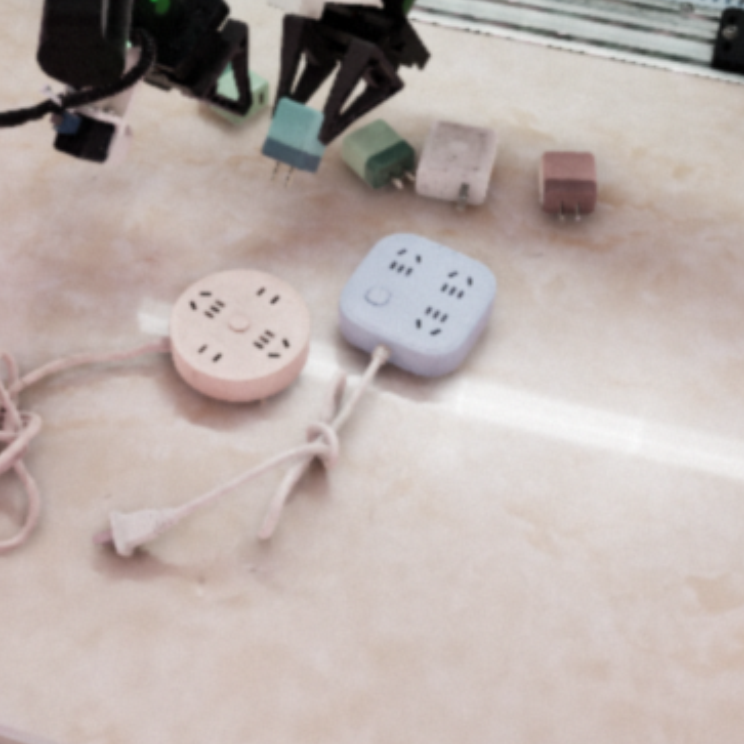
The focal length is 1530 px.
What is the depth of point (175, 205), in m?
1.205
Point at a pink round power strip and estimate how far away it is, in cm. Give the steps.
Pixel: (257, 359)
Edge pixels: (184, 293), (296, 377)
Span in the image = √((296 - 184)² + (377 - 293)²) = 140 px
Actual span ≈ 10.4 cm
Distance = focal length · actual span / span in the image = 1530 · 10.4 / 140 = 113.7 cm
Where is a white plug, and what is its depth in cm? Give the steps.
Pixel: (468, 148)
Edge pixels: (446, 199), (465, 125)
Span in the image = √((465 - 446)² + (199 - 125)²) = 76 px
Actual span ≈ 6.2 cm
Distance = focal length · actual span / span in the image = 1530 · 6.2 / 76 = 124.8 cm
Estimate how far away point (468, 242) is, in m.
1.175
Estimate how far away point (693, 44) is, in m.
1.311
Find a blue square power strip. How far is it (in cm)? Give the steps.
Pixel: (433, 296)
Edge pixels: (358, 264), (474, 342)
Span in the image = √((474 - 358)² + (342 - 264)²) = 140 px
Actual span ≈ 10.3 cm
Distance = focal length · actual span / span in the image = 1530 · 10.3 / 140 = 112.6 cm
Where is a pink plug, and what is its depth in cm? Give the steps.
Pixel: (572, 175)
Edge pixels: (568, 152), (568, 214)
Span in the image = 214 - 152 = 62 px
Actual span ≈ 5.0 cm
Distance = focal length · actual span / span in the image = 1530 · 5.0 / 62 = 123.4 cm
